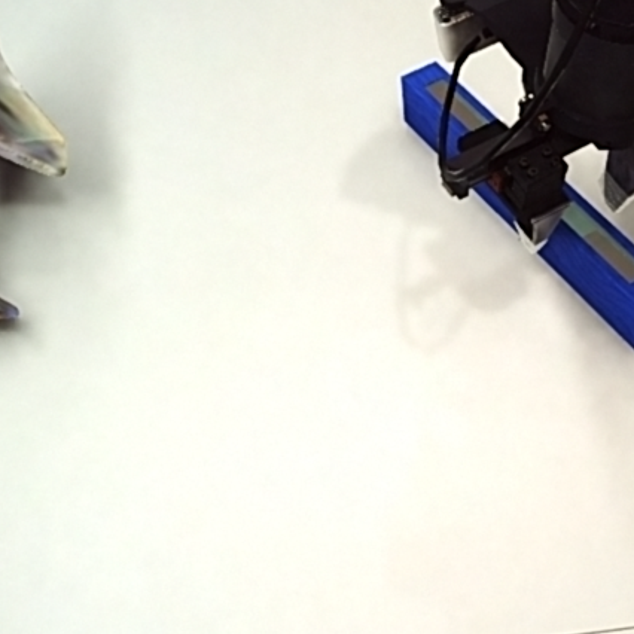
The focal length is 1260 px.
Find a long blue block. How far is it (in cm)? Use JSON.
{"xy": [606, 277], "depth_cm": 65.1}
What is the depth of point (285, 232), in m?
0.728
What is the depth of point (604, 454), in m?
0.628
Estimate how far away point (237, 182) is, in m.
0.755
